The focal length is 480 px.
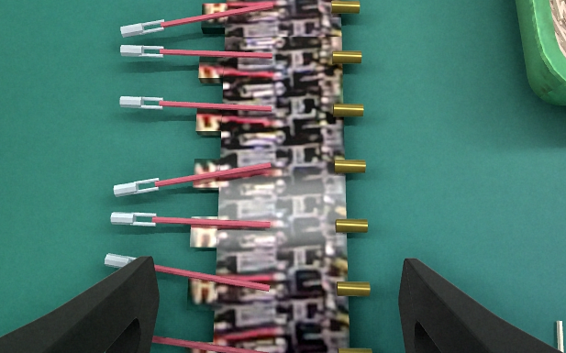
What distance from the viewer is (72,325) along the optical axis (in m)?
0.07

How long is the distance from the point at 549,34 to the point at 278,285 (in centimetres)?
9.0

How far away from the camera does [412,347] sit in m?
0.10

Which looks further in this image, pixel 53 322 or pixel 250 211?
pixel 250 211

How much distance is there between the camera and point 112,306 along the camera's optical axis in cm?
8.8

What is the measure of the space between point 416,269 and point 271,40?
0.251 feet

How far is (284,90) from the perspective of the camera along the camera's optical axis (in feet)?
0.44

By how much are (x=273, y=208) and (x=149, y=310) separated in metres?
0.04

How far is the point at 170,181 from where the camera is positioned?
12.5 cm

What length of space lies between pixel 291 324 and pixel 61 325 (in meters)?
0.06

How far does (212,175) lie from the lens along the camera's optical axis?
0.410 feet

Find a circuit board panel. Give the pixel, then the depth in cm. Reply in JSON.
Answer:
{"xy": [294, 224], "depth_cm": 12.6}

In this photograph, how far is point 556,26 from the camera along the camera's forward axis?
13.1cm

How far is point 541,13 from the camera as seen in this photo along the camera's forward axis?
11.5cm

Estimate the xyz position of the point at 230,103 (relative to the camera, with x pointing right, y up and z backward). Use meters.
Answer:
(-0.015, 0.021, -0.134)

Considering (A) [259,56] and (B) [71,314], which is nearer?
(B) [71,314]

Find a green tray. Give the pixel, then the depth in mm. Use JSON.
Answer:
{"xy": [533, 5], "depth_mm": 115}

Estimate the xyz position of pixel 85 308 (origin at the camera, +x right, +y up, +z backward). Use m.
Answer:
(-0.033, -0.022, -0.081)

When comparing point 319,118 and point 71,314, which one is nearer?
point 71,314
